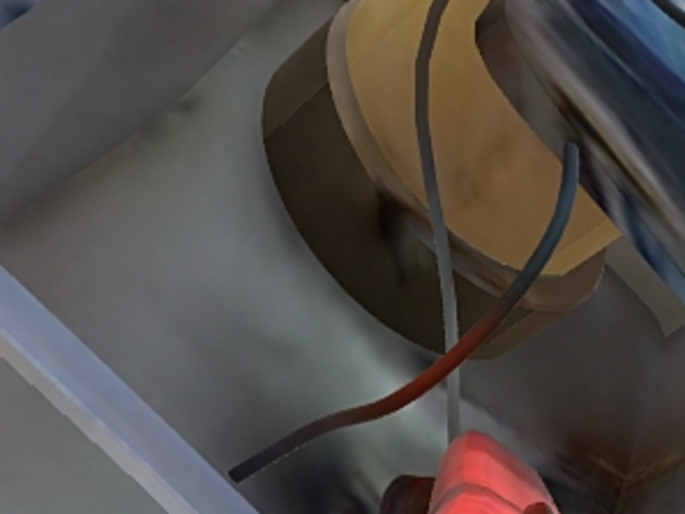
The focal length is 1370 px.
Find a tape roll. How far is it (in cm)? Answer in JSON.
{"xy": [356, 174], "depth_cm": 28.9}
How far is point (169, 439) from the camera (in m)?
0.16
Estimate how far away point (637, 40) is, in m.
0.28
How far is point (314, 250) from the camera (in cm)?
29.9
